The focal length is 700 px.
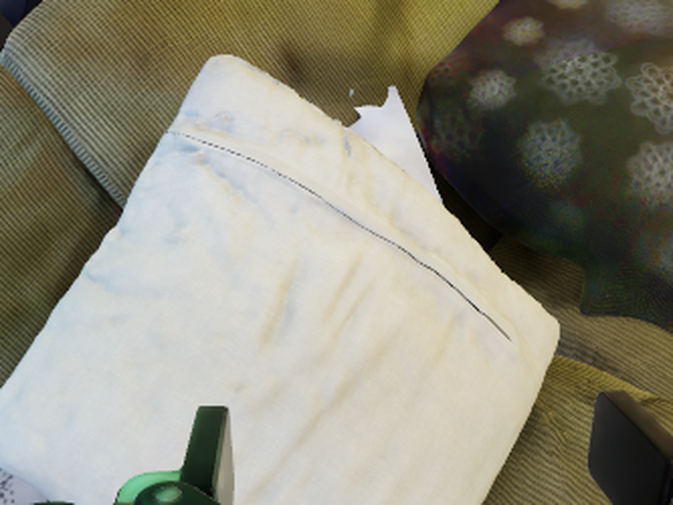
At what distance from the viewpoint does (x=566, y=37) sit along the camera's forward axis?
0.809 m

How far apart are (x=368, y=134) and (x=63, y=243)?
36.4 centimetres

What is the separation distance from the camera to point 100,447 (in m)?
0.464

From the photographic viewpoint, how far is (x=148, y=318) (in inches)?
19.38

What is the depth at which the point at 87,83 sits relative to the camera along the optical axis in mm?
639

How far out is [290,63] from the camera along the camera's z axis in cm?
76.9

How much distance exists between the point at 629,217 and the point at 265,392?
0.471 meters

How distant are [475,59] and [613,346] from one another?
378 millimetres

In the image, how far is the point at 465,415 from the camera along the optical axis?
560mm

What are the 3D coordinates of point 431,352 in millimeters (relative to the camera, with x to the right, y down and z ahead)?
(76, 79, 551)

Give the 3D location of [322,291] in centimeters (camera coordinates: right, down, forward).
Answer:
(-1.0, 2.9, 51.3)

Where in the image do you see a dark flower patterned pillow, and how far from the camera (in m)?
(663, 110), 0.733 m

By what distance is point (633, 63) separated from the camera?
0.763m

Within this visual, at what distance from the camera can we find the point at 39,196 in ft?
2.139
